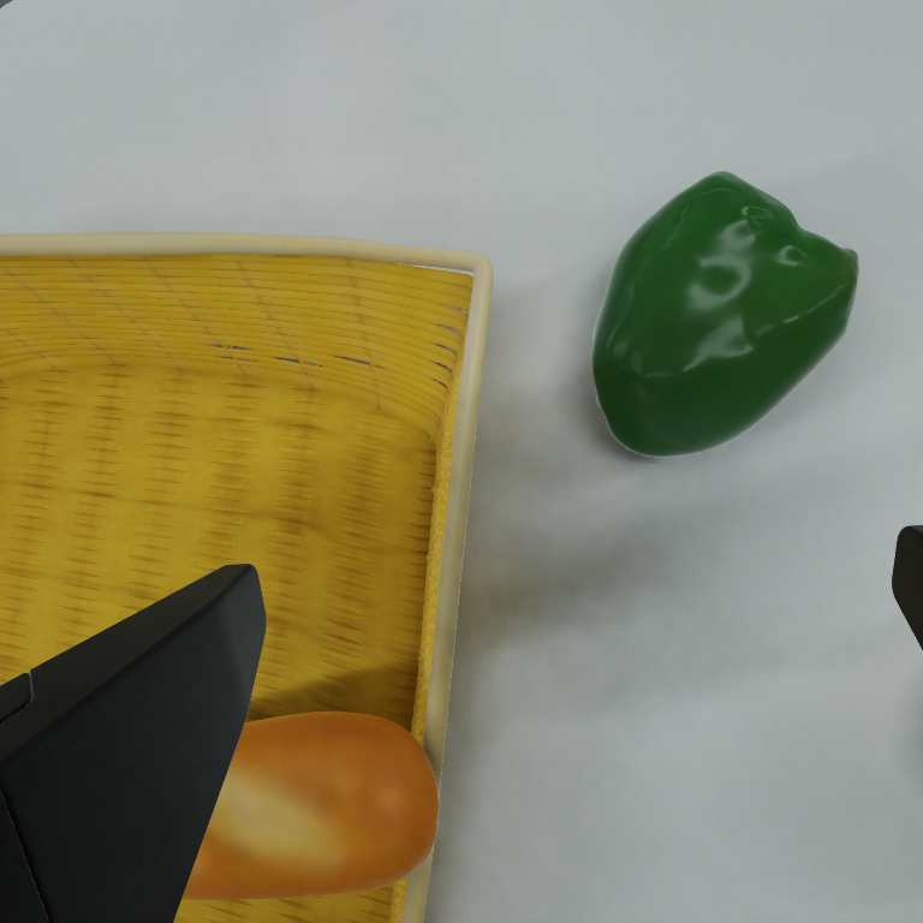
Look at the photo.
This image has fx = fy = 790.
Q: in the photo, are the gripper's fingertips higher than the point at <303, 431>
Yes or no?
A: no
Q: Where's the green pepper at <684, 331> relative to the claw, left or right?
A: right
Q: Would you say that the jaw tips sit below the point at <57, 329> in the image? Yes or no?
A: yes
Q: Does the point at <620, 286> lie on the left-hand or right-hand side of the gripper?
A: right
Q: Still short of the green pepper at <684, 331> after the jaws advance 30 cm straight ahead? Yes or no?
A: no
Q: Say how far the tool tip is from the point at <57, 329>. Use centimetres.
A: 34.0 cm
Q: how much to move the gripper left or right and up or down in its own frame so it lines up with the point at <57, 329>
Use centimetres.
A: 21.1 cm to the left; 2.1 cm down
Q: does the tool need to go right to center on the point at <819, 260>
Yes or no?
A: yes
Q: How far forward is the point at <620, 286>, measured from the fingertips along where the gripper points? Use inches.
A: 6.7 in
